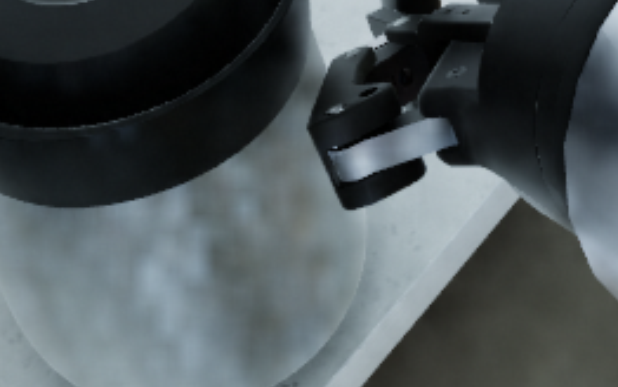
In camera coordinates, the point at (166,43) has a depth of 27.0 centimetres.
In camera coordinates, the point at (522,319) has a depth of 57.6 centimetres.
In camera coordinates, the point at (298,8) has a depth of 28.0 centimetres.
